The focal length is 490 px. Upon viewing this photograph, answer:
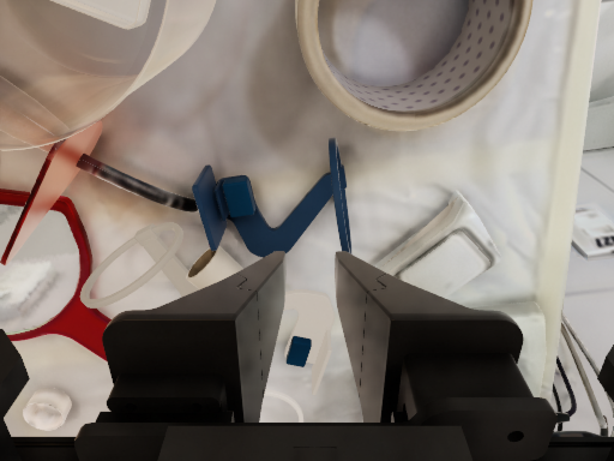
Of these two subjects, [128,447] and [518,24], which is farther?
[518,24]

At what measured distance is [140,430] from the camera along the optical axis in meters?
0.092

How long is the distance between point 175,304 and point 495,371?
0.071 meters

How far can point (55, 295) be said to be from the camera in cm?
30.5

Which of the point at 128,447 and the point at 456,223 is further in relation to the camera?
the point at 456,223

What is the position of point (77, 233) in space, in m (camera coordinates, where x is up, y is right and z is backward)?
(-0.002, -0.134, -0.283)

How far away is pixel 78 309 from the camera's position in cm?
30.8

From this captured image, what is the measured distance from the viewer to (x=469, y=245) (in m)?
0.269

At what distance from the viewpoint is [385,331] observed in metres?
0.106

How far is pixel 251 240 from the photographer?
0.937ft

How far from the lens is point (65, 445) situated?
0.344ft

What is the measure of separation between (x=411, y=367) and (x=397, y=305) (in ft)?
0.046

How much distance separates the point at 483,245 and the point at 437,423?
0.658ft

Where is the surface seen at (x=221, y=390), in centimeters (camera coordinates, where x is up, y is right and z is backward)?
(-3.5, -1.9, -10.6)

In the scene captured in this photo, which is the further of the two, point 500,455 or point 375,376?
point 375,376

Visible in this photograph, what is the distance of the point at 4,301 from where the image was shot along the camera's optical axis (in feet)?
1.008

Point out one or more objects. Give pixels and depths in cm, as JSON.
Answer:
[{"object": "off-white holder", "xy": [312, 315], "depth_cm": 31.2}, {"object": "blue ring holder", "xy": [212, 209], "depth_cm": 26.0}, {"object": "white ring holder", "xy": [161, 252], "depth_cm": 28.6}, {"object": "small white container", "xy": [444, 259], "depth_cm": 27.4}, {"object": "beige tape roll", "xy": [492, 55], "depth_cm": 19.8}, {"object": "small white cap", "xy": [52, 408], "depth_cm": 35.5}]

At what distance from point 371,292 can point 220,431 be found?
5.4 centimetres
